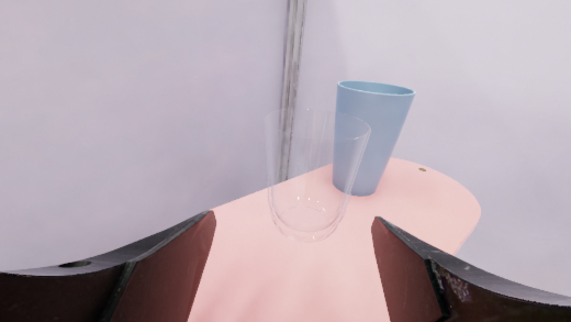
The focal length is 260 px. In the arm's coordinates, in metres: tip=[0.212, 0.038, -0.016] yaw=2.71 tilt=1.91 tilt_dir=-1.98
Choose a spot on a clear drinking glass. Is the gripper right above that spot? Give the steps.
Clear drinking glass: at (304, 166)
Spot straight below the gripper: (284, 298)
Gap right in the picture ≈ 0.006 m
Gap up in the picture ≈ 0.046 m
Picture right, in the arm's axes = (cos(yaw), sin(yaw)) = (cos(2.71), sin(2.71)) = (-0.908, 0.418)
Picture up, in the arm's axes = (-sin(yaw), cos(yaw)) = (-0.418, -0.908)
Move = gap right × picture right + gap up × picture up = 0.006 × (-0.908, 0.418) + 0.046 × (-0.418, -0.908) = (-0.025, -0.039) m
Goal = tip + move = (0.212, 0.038) + (-0.025, -0.039) = (0.187, -0.001) m
Distance to move = √((-0.025)² + (-0.039)²) = 0.046 m
Lined up (within 0.02 m)? 0.046 ≥ 0.02, so no
